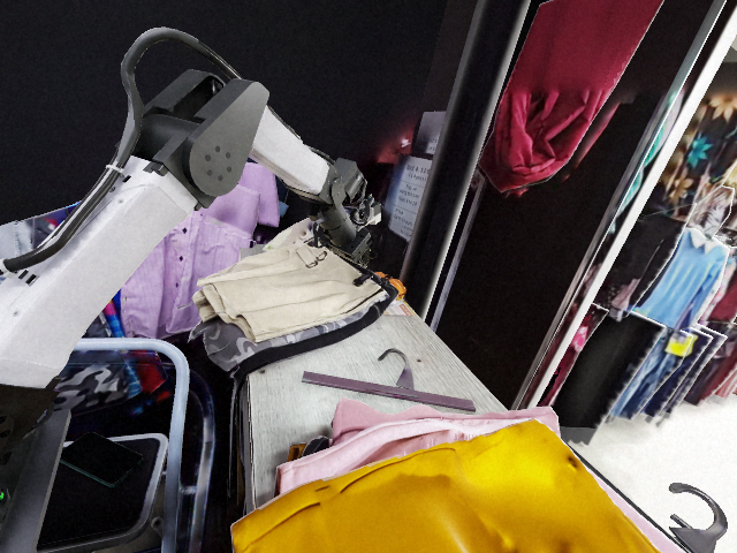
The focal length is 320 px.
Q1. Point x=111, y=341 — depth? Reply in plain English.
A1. Seen from the camera, point x=111, y=341 lies at a depth of 68cm.

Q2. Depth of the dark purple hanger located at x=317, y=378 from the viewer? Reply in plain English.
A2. The dark purple hanger located at x=317, y=378 appears at a camera distance of 52cm.

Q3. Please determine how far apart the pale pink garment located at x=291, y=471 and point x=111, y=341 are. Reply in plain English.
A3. The direct distance between the pale pink garment located at x=291, y=471 and point x=111, y=341 works out to 58cm.

